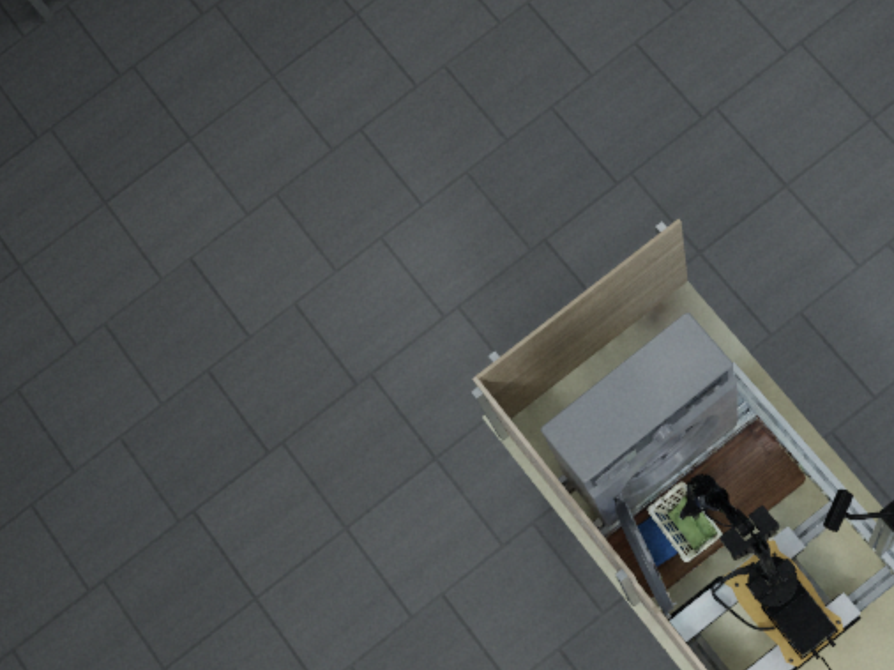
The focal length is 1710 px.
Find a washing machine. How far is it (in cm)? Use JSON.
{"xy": [659, 391], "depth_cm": 326.5}
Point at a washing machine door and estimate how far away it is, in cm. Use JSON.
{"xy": [651, 575], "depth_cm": 332.5}
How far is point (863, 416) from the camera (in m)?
4.524
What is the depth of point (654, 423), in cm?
325.0
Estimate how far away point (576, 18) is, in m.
4.941
